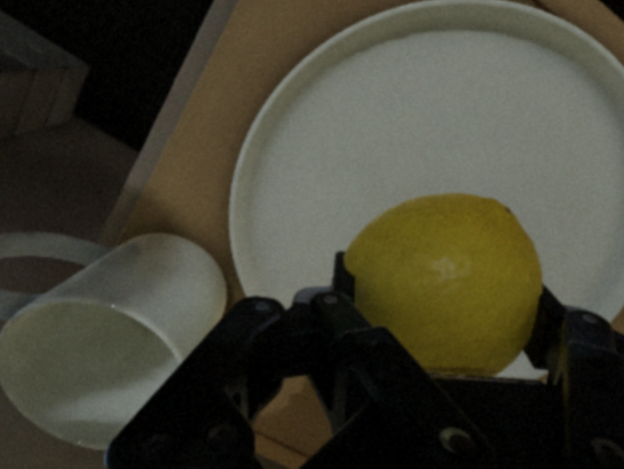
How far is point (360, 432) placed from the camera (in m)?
0.08

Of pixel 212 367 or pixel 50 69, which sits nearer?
pixel 212 367

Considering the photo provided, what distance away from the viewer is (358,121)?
0.24 m

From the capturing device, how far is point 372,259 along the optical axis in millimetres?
134

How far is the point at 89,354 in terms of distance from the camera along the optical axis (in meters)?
0.27

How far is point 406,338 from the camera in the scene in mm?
127

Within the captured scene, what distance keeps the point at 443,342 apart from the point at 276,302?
5.1 centimetres

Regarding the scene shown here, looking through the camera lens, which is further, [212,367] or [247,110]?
[247,110]

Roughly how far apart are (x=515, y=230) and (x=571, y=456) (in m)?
0.08

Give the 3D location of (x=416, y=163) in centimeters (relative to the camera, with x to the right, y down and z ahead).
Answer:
(6.4, -4.3, 25.1)

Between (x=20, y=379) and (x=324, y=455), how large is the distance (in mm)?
213

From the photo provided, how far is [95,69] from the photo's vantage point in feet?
3.16

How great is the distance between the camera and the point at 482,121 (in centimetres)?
23.8

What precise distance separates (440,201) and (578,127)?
0.16 meters

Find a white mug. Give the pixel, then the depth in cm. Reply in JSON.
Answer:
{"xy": [95, 363], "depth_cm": 26.5}

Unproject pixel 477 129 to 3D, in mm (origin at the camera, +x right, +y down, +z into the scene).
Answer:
(98, -62, 240)

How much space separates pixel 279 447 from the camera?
354mm

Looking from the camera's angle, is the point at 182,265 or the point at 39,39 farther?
the point at 39,39
